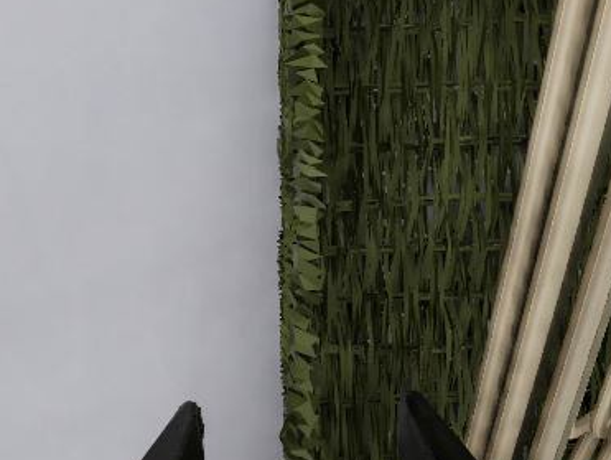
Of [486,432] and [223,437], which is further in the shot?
[223,437]

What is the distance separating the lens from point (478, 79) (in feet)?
0.673

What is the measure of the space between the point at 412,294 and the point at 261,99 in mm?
119

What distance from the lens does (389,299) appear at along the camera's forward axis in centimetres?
19.0

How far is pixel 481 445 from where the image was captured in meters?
0.116

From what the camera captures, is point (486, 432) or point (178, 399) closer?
point (486, 432)

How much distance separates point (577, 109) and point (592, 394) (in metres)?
0.167

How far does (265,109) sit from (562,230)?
14.9cm

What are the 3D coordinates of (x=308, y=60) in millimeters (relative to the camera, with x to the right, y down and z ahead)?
(1, -31, 82)

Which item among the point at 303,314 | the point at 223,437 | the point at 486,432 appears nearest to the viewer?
the point at 303,314

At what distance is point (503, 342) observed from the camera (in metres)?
0.106

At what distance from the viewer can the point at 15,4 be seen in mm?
207

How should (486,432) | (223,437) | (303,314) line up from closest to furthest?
1. (303,314)
2. (486,432)
3. (223,437)

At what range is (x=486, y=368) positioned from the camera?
0.109m

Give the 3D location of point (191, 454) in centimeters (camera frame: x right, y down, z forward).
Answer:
(-2.4, 4.8, 8.3)

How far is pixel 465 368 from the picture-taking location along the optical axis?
0.628 ft

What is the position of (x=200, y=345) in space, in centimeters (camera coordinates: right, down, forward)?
(-5.1, 5.8, 19.5)

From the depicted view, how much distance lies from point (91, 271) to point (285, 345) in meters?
0.123

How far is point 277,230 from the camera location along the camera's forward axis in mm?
202

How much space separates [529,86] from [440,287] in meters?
0.105

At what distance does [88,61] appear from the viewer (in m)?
0.206

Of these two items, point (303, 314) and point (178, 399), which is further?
point (178, 399)

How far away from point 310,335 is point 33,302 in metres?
0.177
